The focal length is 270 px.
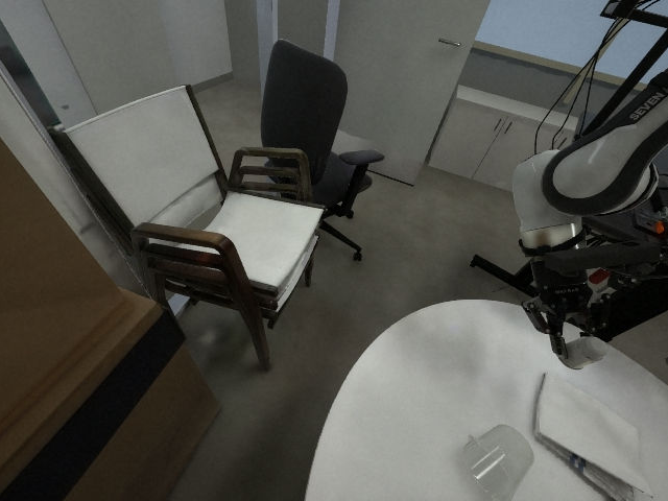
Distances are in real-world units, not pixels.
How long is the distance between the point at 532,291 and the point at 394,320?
0.911 meters

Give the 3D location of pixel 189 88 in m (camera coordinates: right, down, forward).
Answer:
(-0.483, -0.547, 0.924)

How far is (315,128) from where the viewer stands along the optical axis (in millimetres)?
1044

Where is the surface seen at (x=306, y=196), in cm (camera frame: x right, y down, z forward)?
(-10.8, -21.7, 109.1)

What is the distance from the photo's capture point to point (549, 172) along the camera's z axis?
0.371m

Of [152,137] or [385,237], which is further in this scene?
[385,237]

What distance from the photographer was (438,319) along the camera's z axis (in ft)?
2.117

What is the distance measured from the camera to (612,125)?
31.9 centimetres

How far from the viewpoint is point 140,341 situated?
21.43 inches

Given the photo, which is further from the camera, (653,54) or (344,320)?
(344,320)

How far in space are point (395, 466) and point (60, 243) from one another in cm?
61.5

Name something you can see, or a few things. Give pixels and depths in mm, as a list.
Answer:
- clear plastic cup [482, 454]: 469 mm
- white folded towel [613, 457]: 467 mm
- office chair [301, 113]: 1044 mm

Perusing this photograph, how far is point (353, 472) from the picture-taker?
433 mm

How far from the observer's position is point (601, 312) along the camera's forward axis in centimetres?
44.1

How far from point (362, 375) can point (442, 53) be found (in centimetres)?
205.9

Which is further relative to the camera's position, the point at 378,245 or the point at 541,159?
the point at 378,245

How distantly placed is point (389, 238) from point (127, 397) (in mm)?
1637

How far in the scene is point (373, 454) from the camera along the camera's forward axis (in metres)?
0.451
